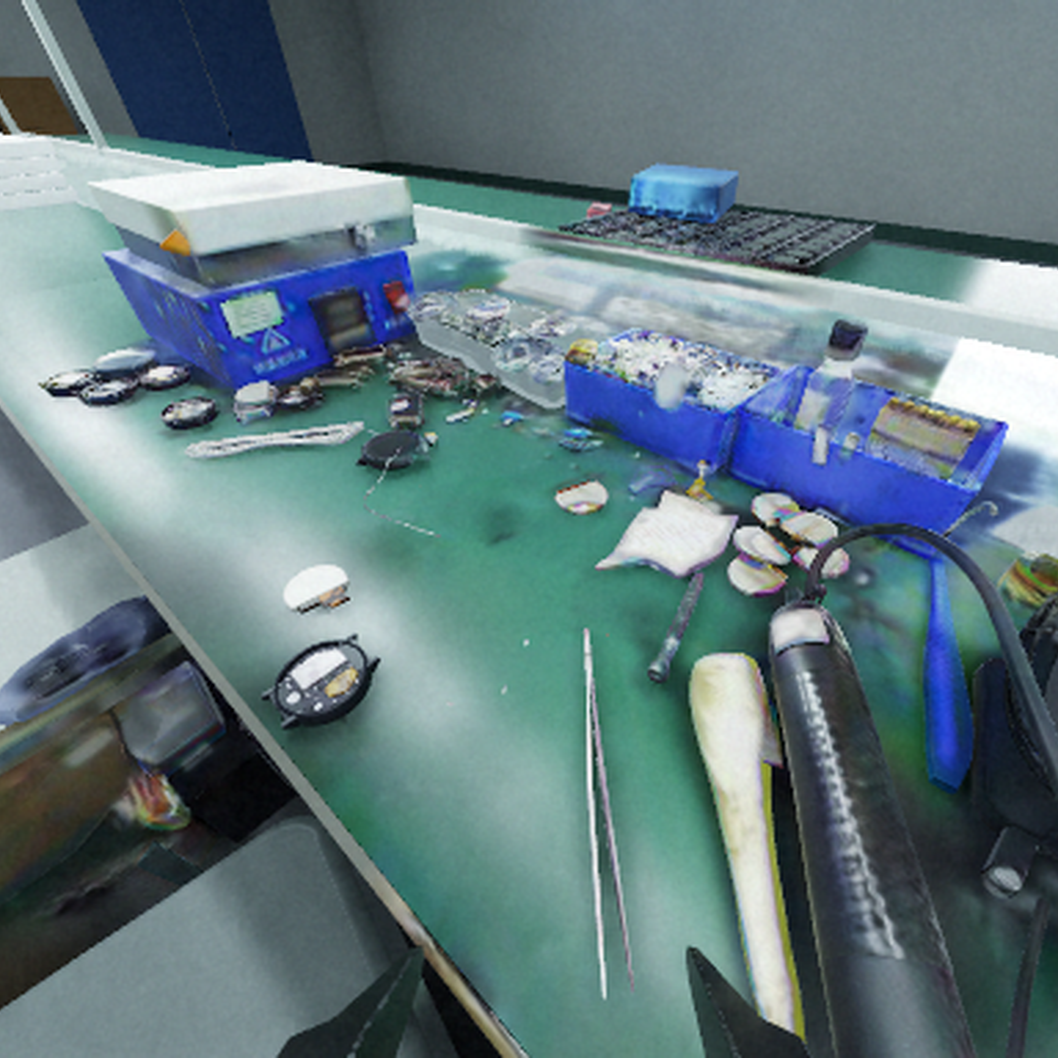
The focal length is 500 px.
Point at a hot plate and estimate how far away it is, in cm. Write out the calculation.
Position in the image: (312, 274)
Endpoints: (121, 290), (407, 261)
Apparent size = √((407 − 121)² + (290 − 261)²) = 287 px
True size ≈ 29.1 cm
Depth = focal length × true size ÷ apparent size = 500 × 29.1 ÷ 287 = 50.7 cm
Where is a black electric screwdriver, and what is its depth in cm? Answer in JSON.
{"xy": [872, 866], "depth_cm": 15.5}
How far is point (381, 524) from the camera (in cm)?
33.1
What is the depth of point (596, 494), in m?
0.348
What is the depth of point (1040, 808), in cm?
19.0
